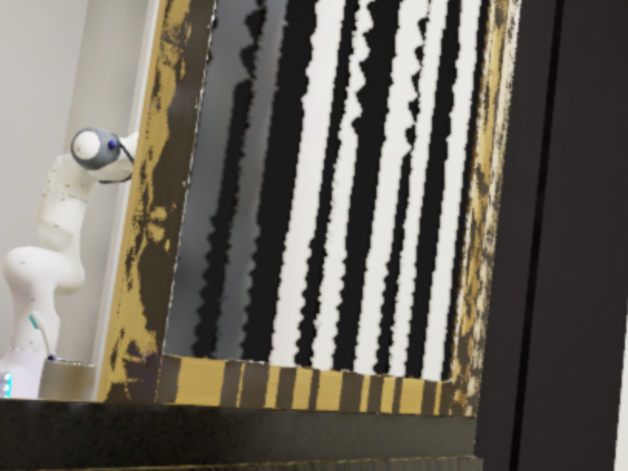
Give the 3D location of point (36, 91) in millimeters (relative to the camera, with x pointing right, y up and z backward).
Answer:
(-1065, 550, -2927)

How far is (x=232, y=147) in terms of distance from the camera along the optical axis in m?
1.092

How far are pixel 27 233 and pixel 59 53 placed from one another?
2.368ft

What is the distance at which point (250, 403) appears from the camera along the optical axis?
1.112 metres

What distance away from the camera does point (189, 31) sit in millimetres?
1061

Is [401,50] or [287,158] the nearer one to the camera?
[287,158]

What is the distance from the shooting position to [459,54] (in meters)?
1.517

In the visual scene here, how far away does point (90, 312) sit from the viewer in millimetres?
2648

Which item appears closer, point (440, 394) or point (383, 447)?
point (383, 447)

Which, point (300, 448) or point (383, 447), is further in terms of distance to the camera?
point (383, 447)

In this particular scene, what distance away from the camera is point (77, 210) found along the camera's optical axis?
73.91 inches

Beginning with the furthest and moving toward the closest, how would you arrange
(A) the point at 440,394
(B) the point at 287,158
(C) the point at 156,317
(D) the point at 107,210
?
(D) the point at 107,210
(A) the point at 440,394
(B) the point at 287,158
(C) the point at 156,317

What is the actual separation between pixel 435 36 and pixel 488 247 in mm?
456

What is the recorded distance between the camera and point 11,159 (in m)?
2.853

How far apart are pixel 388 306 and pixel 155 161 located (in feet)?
1.740

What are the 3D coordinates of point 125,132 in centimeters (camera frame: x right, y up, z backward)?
(-66.8, 36.6, -270.8)

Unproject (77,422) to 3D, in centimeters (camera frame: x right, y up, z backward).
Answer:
(-28.4, -22.5, -90.8)

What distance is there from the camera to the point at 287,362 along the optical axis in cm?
116.8

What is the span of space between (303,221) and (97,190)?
1.755 metres

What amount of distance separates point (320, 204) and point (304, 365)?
0.842ft

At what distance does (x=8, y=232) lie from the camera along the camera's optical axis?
2.841 meters

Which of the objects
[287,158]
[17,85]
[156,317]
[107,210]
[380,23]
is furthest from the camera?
[17,85]

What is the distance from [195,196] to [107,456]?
356 millimetres
